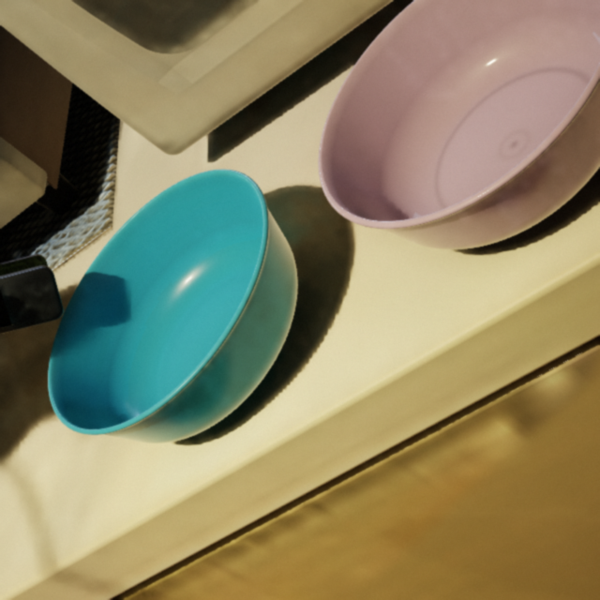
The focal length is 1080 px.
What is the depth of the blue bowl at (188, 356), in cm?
41.3
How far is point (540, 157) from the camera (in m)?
0.31
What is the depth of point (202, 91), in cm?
47.8
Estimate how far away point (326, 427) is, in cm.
38.1
